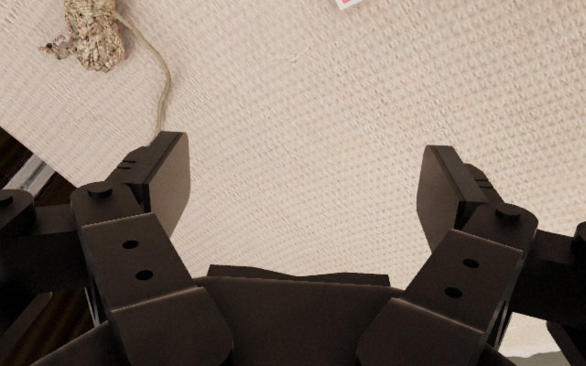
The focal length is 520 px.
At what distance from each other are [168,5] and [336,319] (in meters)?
0.426

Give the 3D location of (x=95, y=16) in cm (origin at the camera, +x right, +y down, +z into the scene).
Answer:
(-16.5, -13.9, 43.7)

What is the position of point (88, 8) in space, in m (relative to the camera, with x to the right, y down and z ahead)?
(-0.167, -0.143, 0.427)

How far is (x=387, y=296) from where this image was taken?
0.273 ft

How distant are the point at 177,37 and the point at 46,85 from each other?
177 mm

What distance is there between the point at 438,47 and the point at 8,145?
901 mm

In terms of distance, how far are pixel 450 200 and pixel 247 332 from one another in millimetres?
66

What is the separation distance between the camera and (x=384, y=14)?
41.2 cm

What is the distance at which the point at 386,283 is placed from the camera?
0.088 meters

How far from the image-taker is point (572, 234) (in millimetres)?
533

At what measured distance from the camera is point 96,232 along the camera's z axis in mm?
86

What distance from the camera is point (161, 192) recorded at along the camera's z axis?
12.6cm

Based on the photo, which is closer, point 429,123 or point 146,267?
point 146,267

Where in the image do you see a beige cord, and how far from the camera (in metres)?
(118, 16), 0.435 metres

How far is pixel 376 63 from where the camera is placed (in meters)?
0.444

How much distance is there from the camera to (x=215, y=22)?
45.1 cm

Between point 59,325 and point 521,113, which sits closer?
point 521,113

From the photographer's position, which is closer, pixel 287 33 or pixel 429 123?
pixel 287 33
